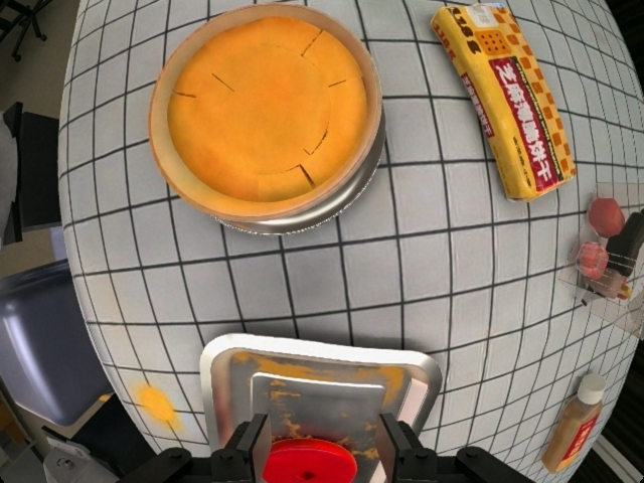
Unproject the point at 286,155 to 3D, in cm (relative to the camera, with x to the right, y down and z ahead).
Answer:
(-1.8, -4.3, 13.2)

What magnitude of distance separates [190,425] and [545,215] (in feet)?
1.230

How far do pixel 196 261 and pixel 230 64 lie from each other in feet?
0.427

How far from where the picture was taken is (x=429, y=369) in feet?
0.579

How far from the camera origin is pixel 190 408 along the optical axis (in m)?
0.203

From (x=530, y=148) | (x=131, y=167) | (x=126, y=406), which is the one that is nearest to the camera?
(x=530, y=148)

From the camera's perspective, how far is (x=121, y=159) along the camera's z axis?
16.8cm

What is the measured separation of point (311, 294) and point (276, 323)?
34 millimetres

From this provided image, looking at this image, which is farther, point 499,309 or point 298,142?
point 499,309

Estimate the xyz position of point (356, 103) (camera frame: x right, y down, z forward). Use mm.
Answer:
(17, -67, 122)

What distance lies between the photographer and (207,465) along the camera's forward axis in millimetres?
71

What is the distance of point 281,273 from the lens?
0.182 meters

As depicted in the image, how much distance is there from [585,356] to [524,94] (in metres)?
0.307

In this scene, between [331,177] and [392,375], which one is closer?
[331,177]

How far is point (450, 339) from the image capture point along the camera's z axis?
0.190 meters

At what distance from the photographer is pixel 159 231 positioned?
177mm

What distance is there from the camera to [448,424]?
206mm
